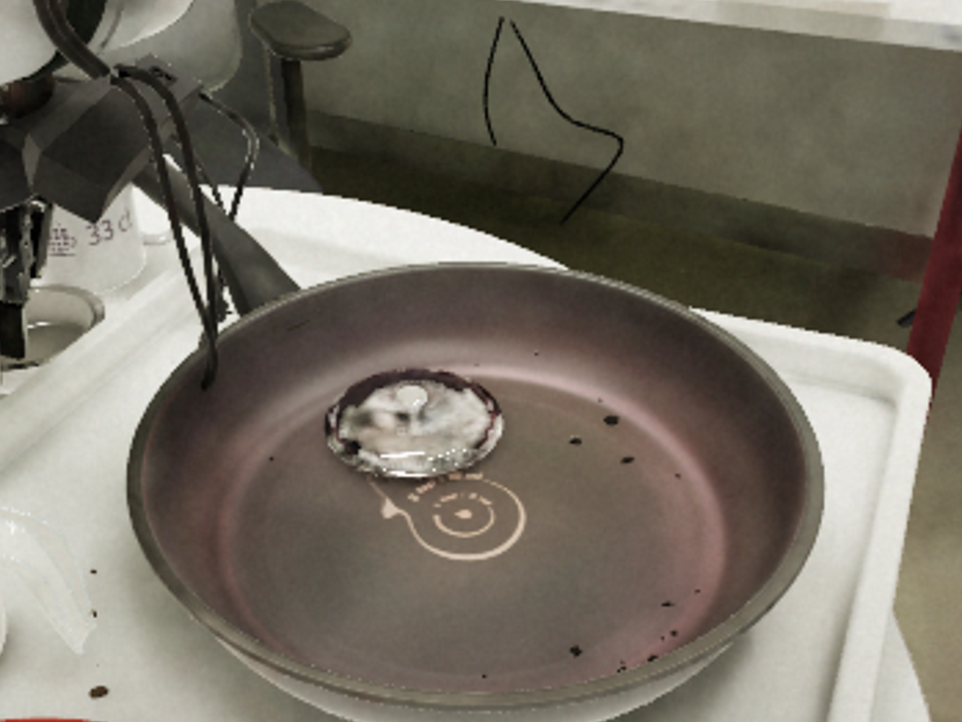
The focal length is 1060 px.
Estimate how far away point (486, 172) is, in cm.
248.6
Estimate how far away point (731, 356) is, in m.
0.53
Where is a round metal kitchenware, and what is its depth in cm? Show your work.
Location: (406, 434)
Endpoints: (325, 424), (500, 424)
Apparent size = 500 - 325 = 175 px
True size: about 9.5 cm
Distance from the camera = focal length * true size / apparent size = 1060 * 9.5 / 175 = 57.5 cm
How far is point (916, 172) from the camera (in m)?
1.92
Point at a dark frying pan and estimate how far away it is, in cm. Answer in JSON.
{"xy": [627, 464], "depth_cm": 53.9}
